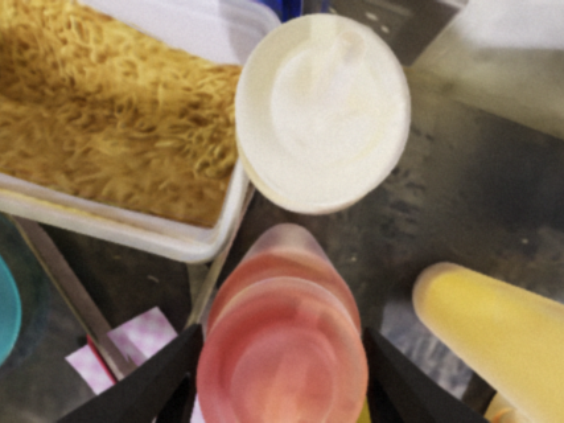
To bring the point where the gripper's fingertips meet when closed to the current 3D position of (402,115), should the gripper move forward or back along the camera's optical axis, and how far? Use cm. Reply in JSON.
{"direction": "back", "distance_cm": 1.7}

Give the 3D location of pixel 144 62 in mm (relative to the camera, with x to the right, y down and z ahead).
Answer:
(-115, -124, 248)

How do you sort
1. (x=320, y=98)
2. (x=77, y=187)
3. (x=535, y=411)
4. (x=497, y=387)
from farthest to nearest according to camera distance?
(x=77, y=187)
(x=497, y=387)
(x=535, y=411)
(x=320, y=98)

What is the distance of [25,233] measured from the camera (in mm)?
268

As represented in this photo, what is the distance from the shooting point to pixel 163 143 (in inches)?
10.26

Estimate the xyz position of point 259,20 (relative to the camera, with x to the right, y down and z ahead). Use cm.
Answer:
(-1.4, -12.4, 19.2)

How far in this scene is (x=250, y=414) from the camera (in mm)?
80

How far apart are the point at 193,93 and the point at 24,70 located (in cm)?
14.3

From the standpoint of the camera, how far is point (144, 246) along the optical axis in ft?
0.637

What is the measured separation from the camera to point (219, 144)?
25.3cm

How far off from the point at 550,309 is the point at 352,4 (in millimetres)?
221

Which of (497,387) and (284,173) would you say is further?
(497,387)

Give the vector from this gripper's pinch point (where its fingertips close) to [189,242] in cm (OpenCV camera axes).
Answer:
(-6.5, -2.2, 10.6)

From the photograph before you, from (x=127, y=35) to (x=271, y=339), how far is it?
26.4 centimetres

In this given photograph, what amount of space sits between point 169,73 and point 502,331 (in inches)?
12.18

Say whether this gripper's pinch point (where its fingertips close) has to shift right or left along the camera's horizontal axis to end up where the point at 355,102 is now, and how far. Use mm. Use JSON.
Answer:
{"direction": "right", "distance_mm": 19}

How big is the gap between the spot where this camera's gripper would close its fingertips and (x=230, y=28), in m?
0.205

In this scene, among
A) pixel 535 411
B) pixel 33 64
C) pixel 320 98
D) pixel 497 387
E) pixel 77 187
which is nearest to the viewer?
pixel 320 98

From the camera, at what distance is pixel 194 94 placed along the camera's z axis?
0.268 m

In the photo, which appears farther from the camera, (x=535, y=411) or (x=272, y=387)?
(x=535, y=411)

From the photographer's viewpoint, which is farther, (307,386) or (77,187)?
(77,187)

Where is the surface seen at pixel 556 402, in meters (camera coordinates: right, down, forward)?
(0.128, 0.089, 0.135)

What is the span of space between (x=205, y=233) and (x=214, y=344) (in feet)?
0.500

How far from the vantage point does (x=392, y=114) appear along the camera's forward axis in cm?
8.5

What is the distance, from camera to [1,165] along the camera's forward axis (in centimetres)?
24.4

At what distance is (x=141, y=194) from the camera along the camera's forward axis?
0.239m

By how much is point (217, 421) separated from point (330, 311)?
0.155 feet
